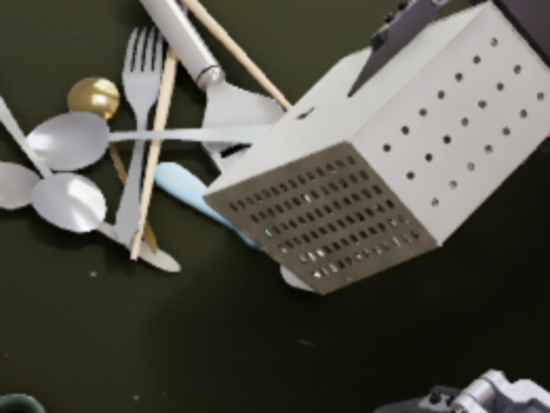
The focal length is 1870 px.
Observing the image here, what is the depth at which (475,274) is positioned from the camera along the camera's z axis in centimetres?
102.2

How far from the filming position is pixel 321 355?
1.000m

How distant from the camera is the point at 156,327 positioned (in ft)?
3.351

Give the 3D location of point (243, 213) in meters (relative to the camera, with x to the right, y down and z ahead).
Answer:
(-0.016, 0.004, 0.942)

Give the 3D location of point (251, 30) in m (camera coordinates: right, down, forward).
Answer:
(-0.014, -0.107, 1.152)

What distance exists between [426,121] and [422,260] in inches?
8.48

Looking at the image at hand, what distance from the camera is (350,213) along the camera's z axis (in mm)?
859

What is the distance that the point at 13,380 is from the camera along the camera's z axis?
3.310ft

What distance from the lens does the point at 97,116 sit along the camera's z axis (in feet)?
3.616

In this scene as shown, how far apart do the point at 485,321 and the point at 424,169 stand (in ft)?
0.657

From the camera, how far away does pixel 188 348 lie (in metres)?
1.011

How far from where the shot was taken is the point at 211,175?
1.084 m
